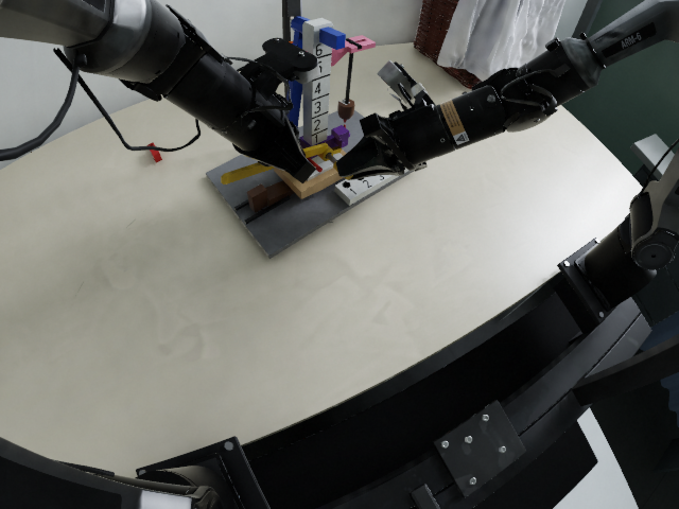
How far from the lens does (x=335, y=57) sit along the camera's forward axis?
1.185 feet

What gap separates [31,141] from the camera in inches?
3.47

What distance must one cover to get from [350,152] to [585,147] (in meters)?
0.630

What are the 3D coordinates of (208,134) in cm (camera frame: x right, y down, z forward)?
(-23.6, -21.7, 57.7)

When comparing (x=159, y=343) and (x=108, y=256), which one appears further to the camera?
(x=108, y=256)

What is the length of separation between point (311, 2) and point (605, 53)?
2.059 feet

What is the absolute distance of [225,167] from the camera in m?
0.521

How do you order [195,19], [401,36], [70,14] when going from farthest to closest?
[401,36]
[195,19]
[70,14]

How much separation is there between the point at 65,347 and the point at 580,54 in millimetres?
685

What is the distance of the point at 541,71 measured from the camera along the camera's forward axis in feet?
0.884

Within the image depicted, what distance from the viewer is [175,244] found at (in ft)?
1.492

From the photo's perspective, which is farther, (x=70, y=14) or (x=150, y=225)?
(x=150, y=225)

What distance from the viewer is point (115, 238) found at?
453 mm

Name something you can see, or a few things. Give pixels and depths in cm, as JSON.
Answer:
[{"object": "lath", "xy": [240, 174], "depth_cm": 37.6}, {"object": "blue block", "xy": [332, 39], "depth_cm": 30.7}, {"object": "wedge", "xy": [267, 197], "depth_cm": 47.2}, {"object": "collar", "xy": [338, 138], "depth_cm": 44.3}]

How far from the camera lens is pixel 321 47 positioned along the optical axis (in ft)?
1.090

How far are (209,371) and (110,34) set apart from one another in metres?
0.350

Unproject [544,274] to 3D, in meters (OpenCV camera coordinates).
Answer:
(0.312, 0.030, 0.470)

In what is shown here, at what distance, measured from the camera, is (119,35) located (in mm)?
127
